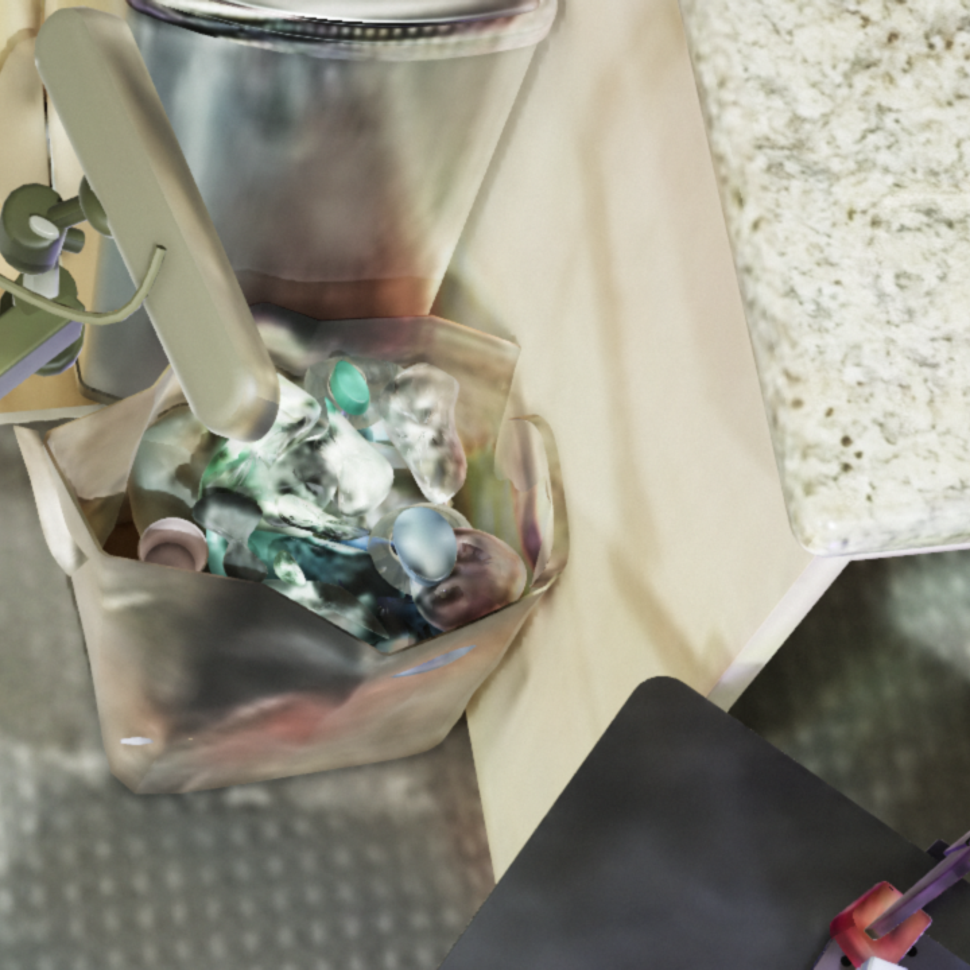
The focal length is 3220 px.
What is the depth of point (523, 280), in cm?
215.3
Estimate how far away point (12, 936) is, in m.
2.364
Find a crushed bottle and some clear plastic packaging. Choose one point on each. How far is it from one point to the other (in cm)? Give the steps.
Crushed bottle: at (438, 535), depth ≈ 214.3 cm
Clear plastic packaging: at (427, 419), depth ≈ 223.2 cm
Gap across the image ≈ 7.9 cm
Depth gap = 223.2 − 214.3 = 8.9 cm
Straight-line distance = √(gap across the image² + depth gap²) = √(7.9² + 8.9²) = 11.9 cm
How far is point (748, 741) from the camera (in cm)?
171.7
